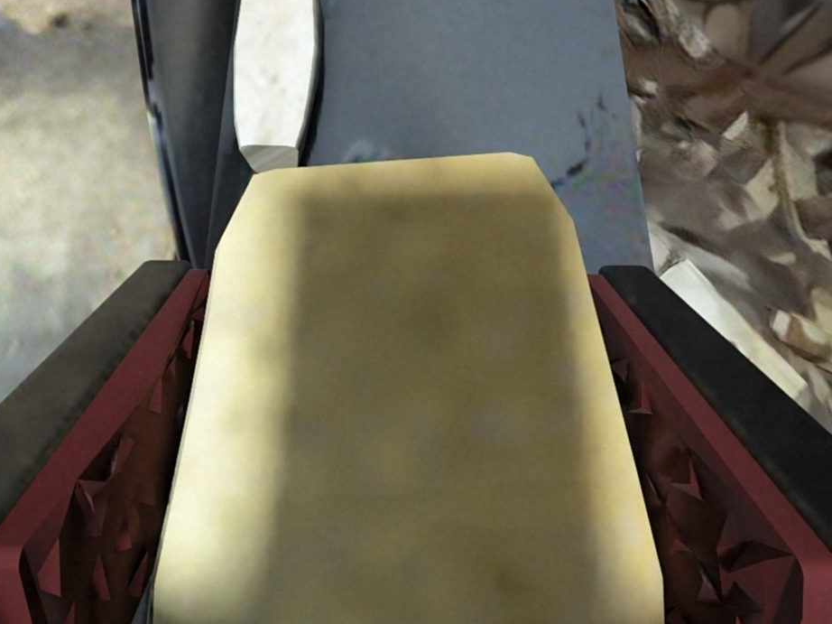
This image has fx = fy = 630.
Question: Tell me the sideways offset of the small pale offcut located at (272, 6) relative to the end effector. (in cm)
Answer: 3.2 cm left.

Question: What is the forward (approach-axis) distance from the jaw tips to the small pale offcut located at (272, 6)? (in cm)
Answer: ~12.8 cm.

